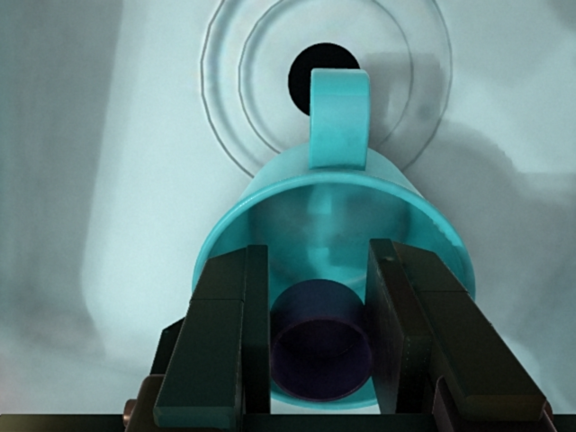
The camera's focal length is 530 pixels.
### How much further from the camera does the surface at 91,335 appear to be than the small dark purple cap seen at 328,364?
roughly 0.057 m

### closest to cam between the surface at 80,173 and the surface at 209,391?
the surface at 209,391

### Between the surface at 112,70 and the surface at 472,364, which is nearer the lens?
the surface at 472,364

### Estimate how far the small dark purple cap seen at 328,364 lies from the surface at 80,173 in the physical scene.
roughly 0.091 m

